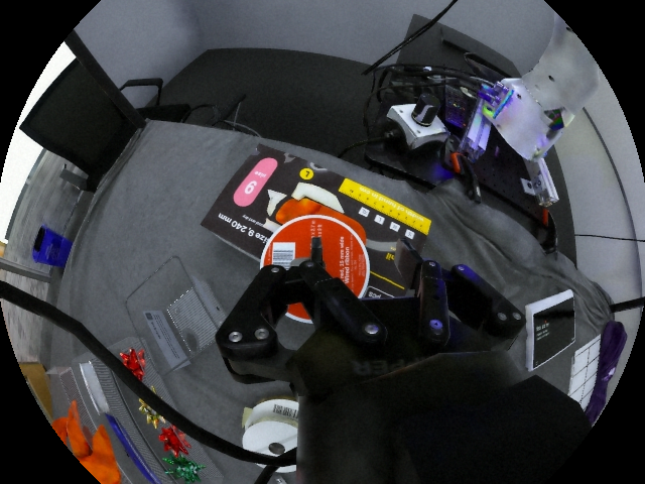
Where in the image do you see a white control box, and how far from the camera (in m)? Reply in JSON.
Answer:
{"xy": [421, 126], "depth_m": 0.305}

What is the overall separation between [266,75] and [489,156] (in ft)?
5.882

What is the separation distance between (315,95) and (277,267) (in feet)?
5.323

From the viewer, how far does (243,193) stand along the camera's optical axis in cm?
24.8

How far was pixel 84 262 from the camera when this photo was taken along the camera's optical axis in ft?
0.874

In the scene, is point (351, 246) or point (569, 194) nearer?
point (351, 246)

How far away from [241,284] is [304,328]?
0.098 metres

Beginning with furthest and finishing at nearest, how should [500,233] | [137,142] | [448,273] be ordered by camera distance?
[137,142] > [500,233] > [448,273]

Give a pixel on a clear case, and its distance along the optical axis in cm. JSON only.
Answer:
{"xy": [174, 328], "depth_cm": 24.4}

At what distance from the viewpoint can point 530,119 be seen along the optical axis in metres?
0.227

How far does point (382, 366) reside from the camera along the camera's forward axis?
0.214 feet

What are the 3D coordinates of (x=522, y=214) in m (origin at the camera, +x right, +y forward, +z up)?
(0.399, 0.324, 0.055)

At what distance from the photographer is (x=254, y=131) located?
4.018 feet

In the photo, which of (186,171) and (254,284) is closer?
(254,284)

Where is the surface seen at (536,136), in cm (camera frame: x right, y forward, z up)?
(37.8, 23.8, 18.6)

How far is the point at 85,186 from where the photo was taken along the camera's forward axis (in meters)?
0.478

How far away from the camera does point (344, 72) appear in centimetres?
147.2

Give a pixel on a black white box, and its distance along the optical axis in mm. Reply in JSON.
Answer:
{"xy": [553, 330], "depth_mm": 240}

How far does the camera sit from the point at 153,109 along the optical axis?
735 millimetres
